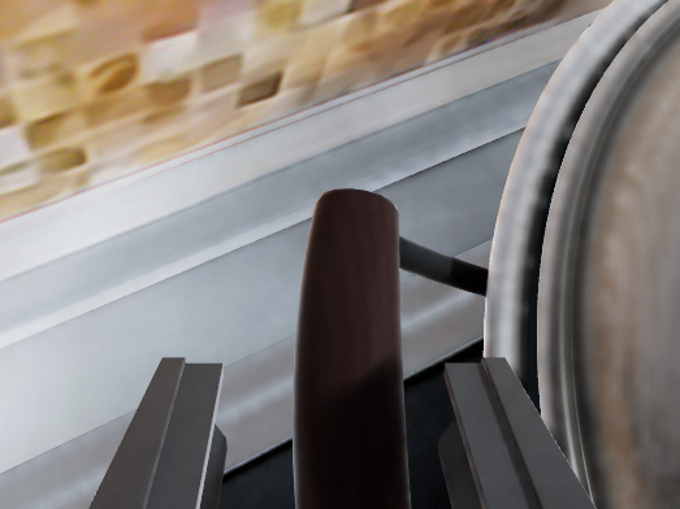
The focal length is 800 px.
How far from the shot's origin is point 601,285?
0.207m

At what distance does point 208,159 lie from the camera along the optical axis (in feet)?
1.108

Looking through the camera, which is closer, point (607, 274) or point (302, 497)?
point (302, 497)

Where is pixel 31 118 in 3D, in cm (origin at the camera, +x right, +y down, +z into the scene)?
(-9.8, -4.3, 25.0)

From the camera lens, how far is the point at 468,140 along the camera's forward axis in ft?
1.448

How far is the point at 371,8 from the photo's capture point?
0.299 meters

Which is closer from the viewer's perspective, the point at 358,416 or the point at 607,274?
the point at 358,416

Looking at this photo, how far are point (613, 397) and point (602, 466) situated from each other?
0.64 inches

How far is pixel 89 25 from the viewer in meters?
0.225

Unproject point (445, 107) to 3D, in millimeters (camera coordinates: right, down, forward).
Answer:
(49, -69, 379)

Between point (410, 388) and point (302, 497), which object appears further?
point (410, 388)

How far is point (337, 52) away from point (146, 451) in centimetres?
21.9

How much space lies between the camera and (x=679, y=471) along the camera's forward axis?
0.179m

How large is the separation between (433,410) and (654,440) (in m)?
0.191

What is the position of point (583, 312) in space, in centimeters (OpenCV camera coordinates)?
(6.2, 1.5, 20.8)

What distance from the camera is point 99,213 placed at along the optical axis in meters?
0.317

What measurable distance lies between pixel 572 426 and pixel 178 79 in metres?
0.171

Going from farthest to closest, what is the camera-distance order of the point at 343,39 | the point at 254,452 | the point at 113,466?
the point at 254,452
the point at 343,39
the point at 113,466

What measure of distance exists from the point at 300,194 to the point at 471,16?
11.1cm

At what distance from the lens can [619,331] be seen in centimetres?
19.8

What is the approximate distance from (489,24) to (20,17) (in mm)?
224

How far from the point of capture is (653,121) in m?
0.226

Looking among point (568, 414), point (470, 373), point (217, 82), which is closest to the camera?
point (470, 373)
